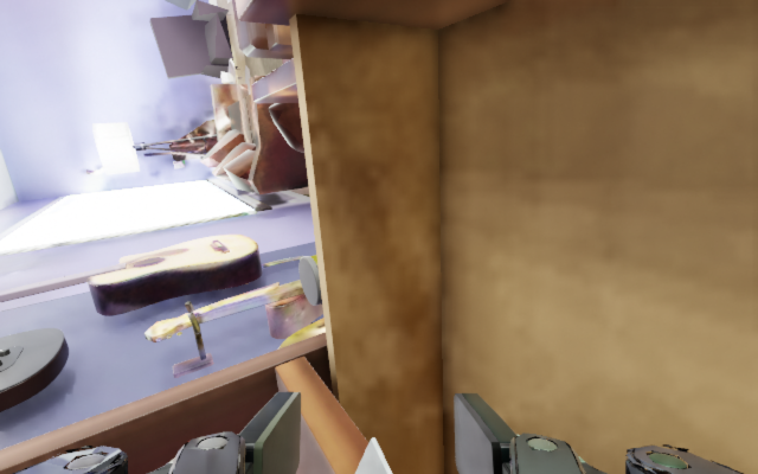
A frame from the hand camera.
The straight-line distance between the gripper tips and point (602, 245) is 121 mm.
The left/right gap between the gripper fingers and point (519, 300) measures 79 mm to the right.
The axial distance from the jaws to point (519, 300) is 86 mm.
